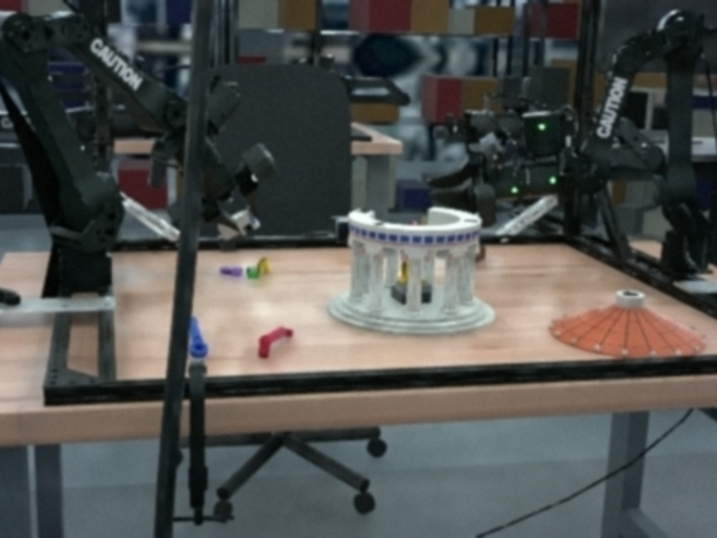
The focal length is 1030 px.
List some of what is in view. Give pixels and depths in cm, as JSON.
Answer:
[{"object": "roof", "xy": [632, 338], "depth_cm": 132.1}, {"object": "temple", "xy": [374, 313], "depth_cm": 139.1}]

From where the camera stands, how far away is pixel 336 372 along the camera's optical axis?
1.15 metres

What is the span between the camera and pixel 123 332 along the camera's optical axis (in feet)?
4.37

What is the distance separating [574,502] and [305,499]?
722 millimetres

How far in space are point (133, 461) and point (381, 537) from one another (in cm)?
80.1

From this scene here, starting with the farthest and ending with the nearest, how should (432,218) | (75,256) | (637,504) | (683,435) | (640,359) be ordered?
(683,435) → (637,504) → (432,218) → (75,256) → (640,359)

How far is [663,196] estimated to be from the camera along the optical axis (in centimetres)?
158.4

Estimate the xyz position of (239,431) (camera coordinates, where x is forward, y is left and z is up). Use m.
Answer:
(1.114, 0.128, -0.175)

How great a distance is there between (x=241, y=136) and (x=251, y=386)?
1841 mm

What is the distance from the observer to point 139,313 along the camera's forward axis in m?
1.42

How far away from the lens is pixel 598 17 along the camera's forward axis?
1855 mm

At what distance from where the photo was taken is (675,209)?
1.58 metres

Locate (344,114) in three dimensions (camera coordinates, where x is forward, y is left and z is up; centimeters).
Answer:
(294.1, 4.1, 44.1)

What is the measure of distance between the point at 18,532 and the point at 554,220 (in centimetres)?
135.0

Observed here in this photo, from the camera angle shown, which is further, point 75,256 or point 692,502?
point 692,502

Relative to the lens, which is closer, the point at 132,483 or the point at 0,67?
the point at 0,67

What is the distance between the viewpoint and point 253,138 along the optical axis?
113.74 inches

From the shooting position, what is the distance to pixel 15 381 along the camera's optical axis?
1.14 metres
